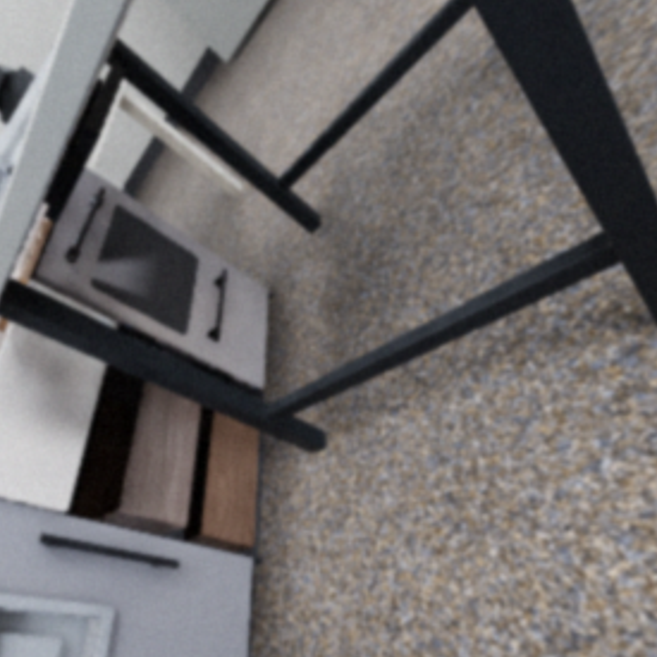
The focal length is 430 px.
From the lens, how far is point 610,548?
44.5 centimetres

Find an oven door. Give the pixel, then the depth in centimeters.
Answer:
[154, 271], 84.6 centimeters

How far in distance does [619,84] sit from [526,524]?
23.69 inches

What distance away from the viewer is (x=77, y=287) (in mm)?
685

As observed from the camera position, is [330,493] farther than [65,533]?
Yes

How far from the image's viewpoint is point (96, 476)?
0.72 meters

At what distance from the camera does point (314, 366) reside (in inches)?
34.97

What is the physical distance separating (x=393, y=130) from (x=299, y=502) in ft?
2.76

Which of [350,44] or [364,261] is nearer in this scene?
[364,261]

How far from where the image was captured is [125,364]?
529 mm

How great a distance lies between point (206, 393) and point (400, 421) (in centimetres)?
30.1

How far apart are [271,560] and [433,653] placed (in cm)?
32.1

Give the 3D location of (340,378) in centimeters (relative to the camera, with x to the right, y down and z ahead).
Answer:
(0.5, 7.9, 59.3)

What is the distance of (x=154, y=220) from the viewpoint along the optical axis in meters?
0.92

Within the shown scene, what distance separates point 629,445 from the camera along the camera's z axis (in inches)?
19.26

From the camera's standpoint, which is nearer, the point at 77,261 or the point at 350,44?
the point at 77,261

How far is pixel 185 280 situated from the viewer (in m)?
0.90

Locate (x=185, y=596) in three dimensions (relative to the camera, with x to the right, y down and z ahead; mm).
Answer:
(-221, 413, 553)
